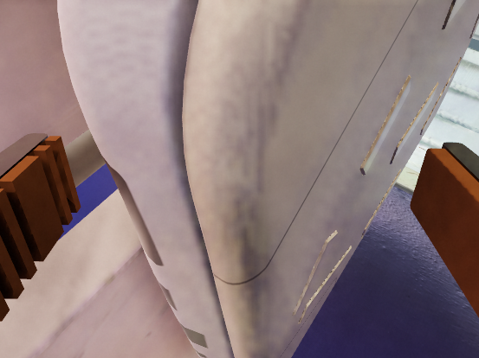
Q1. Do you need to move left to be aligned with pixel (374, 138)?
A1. no

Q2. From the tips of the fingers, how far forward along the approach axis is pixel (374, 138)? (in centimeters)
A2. 2.7 cm

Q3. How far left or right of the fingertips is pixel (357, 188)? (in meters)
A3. right 0.033 m

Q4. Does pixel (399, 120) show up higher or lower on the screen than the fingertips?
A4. higher

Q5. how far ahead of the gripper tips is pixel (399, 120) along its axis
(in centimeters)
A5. 5.4 cm

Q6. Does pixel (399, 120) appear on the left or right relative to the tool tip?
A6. right

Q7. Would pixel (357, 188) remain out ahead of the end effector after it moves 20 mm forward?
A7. yes

